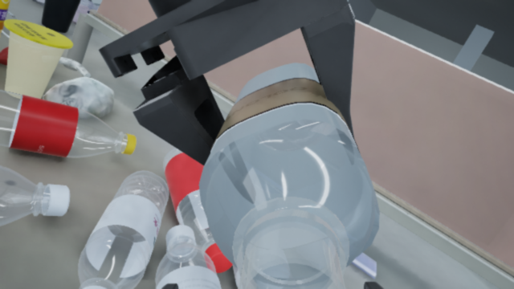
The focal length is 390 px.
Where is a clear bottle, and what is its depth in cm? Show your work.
Pixel: (33, 129)
Endpoints: (55, 155), (66, 105)
Apparent span = sqrt((66 - 55)^2 + (155 - 105)^2) = 51 px
Physical span: about 6.5 cm
Depth = focal length * physical span / apparent span = 390 * 6.5 / 51 = 49.7 cm
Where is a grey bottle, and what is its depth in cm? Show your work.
Pixel: (307, 169)
Endpoints: (206, 217), (362, 158)
Apparent span = sqrt((362 - 206)^2 + (217 - 158)^2) = 167 px
Physical span: about 5.7 cm
Depth = focal length * physical span / apparent span = 390 * 5.7 / 167 = 13.3 cm
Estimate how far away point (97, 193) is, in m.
0.48
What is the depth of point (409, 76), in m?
0.53
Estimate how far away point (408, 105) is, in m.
0.53
